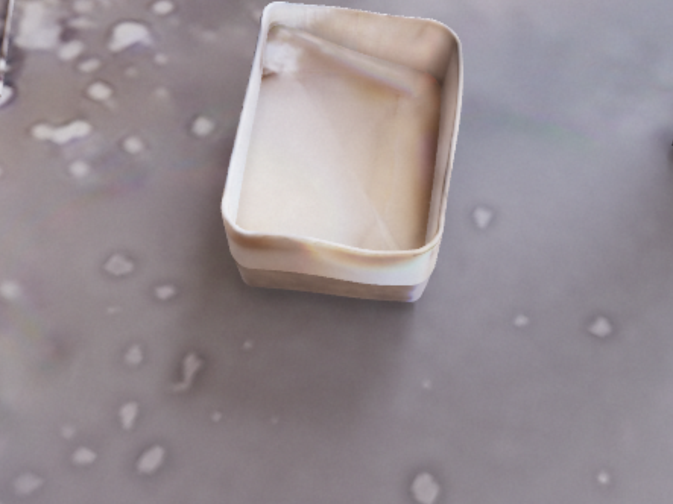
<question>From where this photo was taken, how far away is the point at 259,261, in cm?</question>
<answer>about 51 centimetres</answer>
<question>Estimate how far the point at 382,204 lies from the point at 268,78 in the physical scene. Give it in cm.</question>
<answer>about 10 centimetres</answer>
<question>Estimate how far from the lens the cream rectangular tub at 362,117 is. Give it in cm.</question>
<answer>about 58 centimetres</answer>
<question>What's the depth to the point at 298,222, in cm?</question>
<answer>about 54 centimetres</answer>
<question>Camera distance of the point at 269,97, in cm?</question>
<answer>about 57 centimetres</answer>
